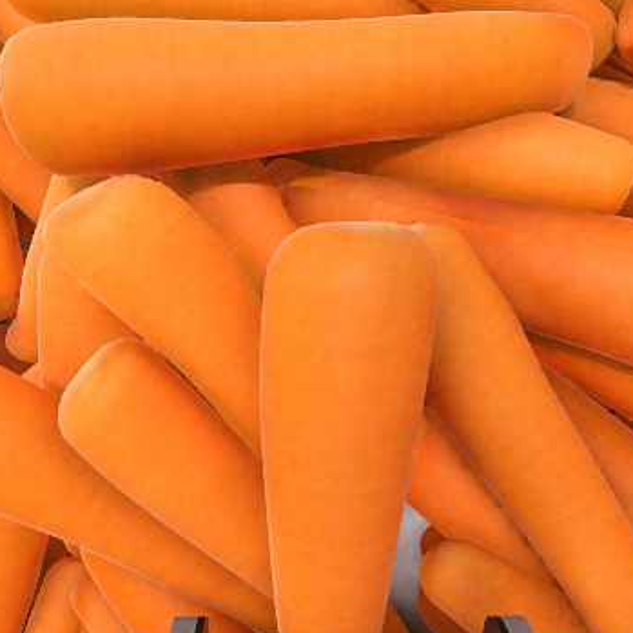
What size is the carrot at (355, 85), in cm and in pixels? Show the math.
Real size ≈ 17.3 cm
Opposite edges: (0, 101), (587, 75)
Apparent size = √((587 − 0)² + (101 − 75)²) = 588 px
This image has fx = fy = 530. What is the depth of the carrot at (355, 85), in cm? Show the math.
Distance = focal length × real size / apparent size = 530 × 17.3 / 588 = 15.6 cm
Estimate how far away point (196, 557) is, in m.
0.20
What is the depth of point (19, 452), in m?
0.17
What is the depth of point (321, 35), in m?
0.15
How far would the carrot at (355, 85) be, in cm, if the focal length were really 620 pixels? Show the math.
Distance = focal length × real size / apparent size = 620 × 17.3 / 588 = 18.2 cm
